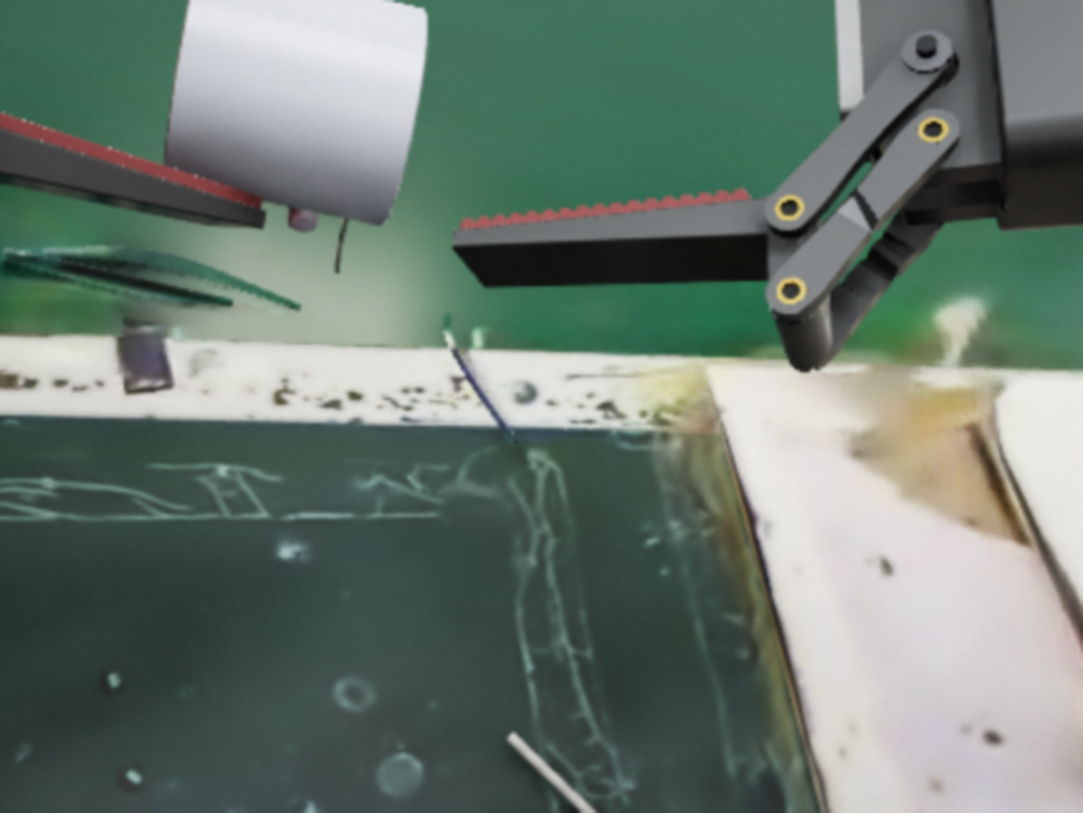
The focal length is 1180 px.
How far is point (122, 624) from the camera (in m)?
0.463
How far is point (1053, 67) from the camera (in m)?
0.241
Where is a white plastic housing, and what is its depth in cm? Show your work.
Pixel: (254, 77)
Endpoints: (172, 89), (409, 148)
Span in pixels = sqrt((409 - 172)^2 + (148 - 89)^2) = 244 px
Actual span: about 5.5 cm
Depth = focal length * actual span / span in pixels = 1180 * 5.5 / 244 = 26.6 cm
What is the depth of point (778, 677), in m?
0.517
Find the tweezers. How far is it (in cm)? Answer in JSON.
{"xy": [41, 262], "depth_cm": 59.8}
